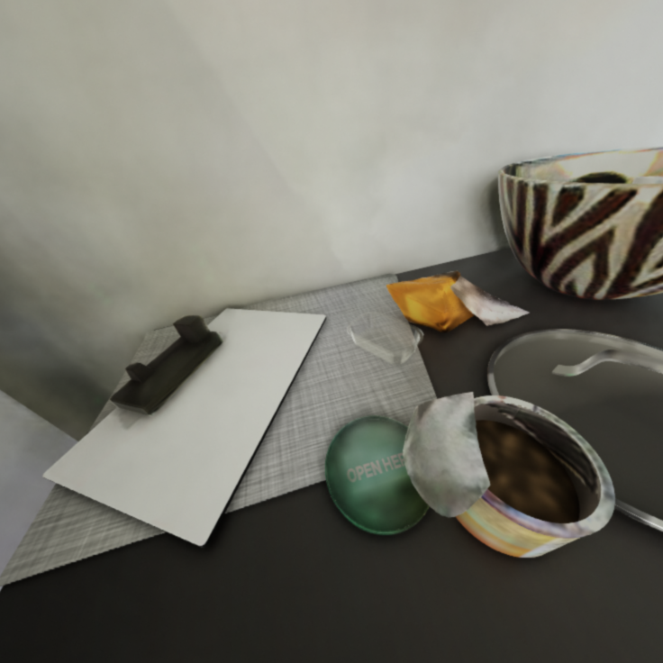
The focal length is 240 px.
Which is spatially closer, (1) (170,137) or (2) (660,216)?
(2) (660,216)

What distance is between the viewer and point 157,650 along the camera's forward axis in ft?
0.48

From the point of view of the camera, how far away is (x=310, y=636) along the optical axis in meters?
0.14

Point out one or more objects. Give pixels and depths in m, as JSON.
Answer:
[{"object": "white board", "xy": [188, 468], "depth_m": 0.224}, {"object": "clear cup", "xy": [369, 333], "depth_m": 0.349}]

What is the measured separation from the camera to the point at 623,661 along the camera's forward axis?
0.12 meters

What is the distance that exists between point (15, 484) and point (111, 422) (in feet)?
0.51

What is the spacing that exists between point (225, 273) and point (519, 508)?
460mm

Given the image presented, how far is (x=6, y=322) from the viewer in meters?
0.39

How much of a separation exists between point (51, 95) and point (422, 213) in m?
0.51

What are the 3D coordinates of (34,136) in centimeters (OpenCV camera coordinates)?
(-34.6, -22.9, 28.4)

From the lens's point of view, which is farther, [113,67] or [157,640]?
[113,67]

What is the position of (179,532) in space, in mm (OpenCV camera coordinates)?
(-116, 153, 186)

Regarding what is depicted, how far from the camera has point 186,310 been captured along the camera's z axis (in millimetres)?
446

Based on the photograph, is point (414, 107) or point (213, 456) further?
point (414, 107)

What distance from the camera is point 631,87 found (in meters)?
0.39

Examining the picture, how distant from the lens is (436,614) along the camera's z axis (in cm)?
14.4

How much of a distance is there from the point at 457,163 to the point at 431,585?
0.53 meters

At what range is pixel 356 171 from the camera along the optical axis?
14.80 inches
